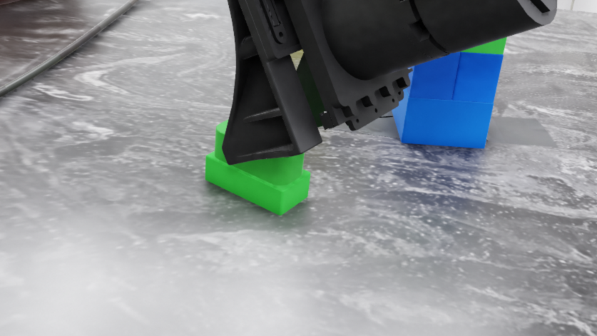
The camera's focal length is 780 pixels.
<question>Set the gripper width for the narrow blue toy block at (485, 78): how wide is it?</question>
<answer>3.1cm.</answer>
